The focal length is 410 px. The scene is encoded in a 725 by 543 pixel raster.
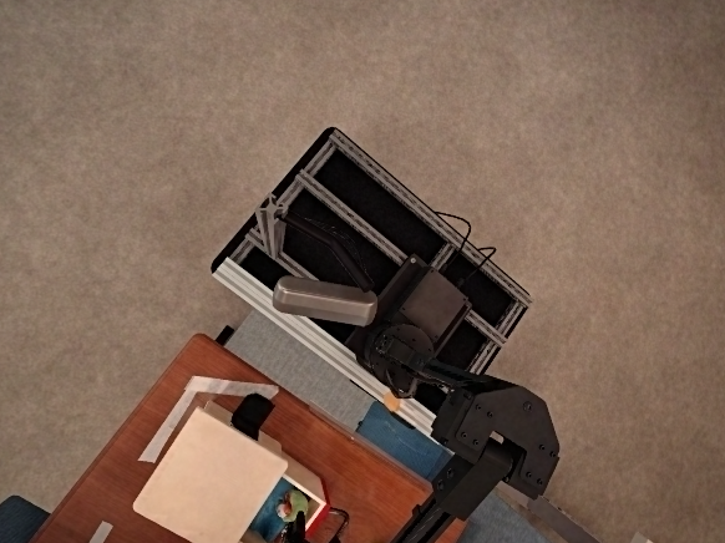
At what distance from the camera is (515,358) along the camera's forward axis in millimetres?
1493

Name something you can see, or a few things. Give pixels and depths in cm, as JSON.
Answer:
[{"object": "drawer box", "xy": [216, 461], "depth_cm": 55.7}]

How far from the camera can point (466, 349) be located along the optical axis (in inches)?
30.83

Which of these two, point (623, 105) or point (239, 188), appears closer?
point (239, 188)

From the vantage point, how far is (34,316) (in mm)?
1188

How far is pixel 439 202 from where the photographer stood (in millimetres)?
1461

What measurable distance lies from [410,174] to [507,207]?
1.291ft

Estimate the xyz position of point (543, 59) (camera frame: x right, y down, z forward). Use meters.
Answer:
(0.705, -0.825, 1.579)

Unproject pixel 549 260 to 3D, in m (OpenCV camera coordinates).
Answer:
(0.717, -0.040, 1.543)

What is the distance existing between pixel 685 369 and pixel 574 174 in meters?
0.93

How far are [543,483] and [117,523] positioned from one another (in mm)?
629

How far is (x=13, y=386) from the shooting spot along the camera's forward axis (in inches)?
46.01

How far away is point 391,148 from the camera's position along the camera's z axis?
1.43 meters

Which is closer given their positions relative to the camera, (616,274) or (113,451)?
(113,451)

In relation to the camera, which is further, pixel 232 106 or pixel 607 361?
pixel 607 361

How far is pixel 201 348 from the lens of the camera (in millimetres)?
655

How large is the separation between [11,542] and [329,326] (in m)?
0.56

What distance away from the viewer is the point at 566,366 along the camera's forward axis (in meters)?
1.53
